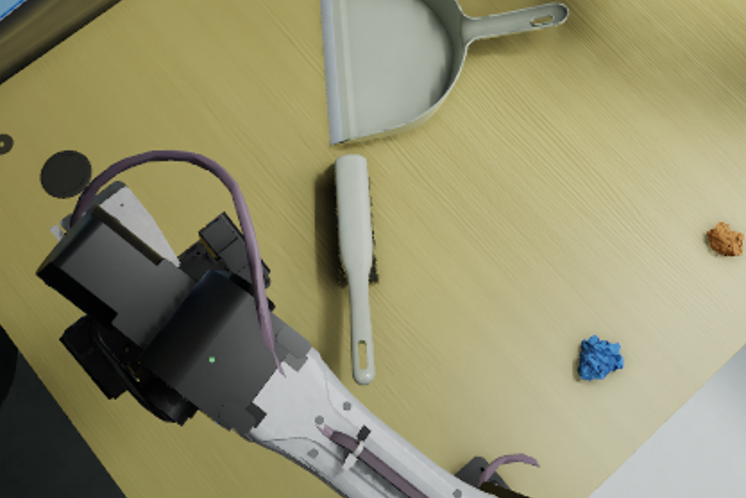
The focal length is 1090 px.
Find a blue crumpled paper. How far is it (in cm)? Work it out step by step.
Position in the image: (594, 348)
Opposite edges: (579, 356), (624, 362)
Size in the image = √((624 − 579)² + (362 − 356)²) = 45 px
Physical size ≈ 4.7 cm
Depth = focal length × physical size ÷ size in the image = 1090 × 4.7 ÷ 45 = 113.8 cm
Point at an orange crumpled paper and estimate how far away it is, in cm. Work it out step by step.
Position in the image: (725, 240)
Opposite edges: (708, 239), (743, 239)
Size in the image = 743 − 708 = 35 px
Physical size ≈ 3.8 cm
Depth = focal length × physical size ÷ size in the image = 1090 × 3.8 ÷ 35 = 118.3 cm
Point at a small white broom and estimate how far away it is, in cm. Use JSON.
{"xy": [360, 221], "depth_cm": 116.4}
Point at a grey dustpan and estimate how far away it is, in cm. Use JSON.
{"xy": [376, 86], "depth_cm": 128.8}
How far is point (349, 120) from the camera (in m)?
1.266
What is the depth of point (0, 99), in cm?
128.2
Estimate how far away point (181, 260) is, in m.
0.785
